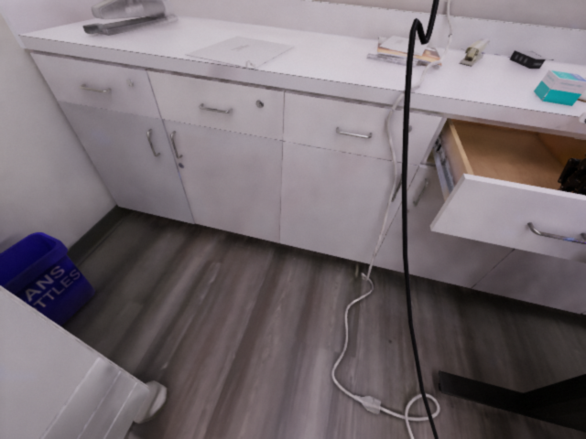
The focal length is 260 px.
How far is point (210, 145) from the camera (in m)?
0.972
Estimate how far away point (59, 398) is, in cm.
52.5
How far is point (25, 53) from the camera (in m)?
0.888
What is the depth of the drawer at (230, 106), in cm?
88.9
